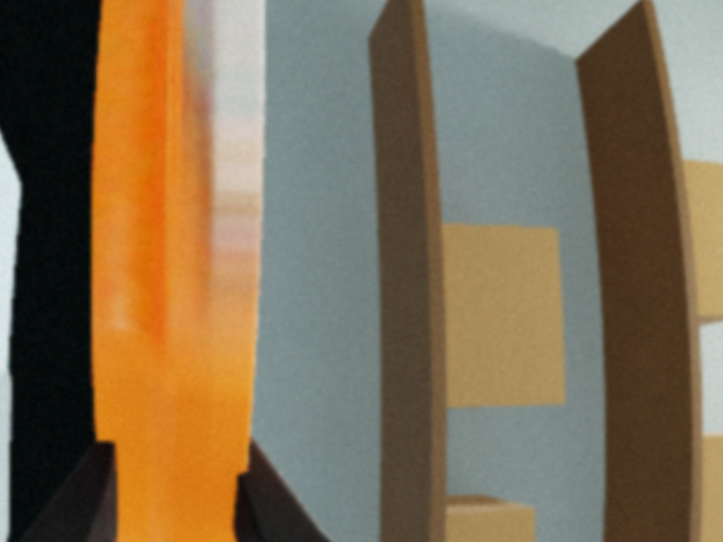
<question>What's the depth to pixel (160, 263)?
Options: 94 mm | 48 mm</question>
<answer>94 mm</answer>
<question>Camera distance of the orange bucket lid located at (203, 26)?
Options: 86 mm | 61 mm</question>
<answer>86 mm</answer>
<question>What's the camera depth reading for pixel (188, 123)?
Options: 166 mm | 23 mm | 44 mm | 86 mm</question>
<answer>86 mm</answer>
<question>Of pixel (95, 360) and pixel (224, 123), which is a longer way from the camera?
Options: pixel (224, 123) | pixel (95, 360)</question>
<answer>pixel (95, 360)</answer>
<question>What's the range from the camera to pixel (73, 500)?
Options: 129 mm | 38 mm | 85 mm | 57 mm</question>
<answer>85 mm</answer>
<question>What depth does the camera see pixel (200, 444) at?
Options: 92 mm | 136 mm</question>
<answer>92 mm</answer>
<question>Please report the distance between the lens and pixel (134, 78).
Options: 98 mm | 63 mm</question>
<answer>98 mm</answer>
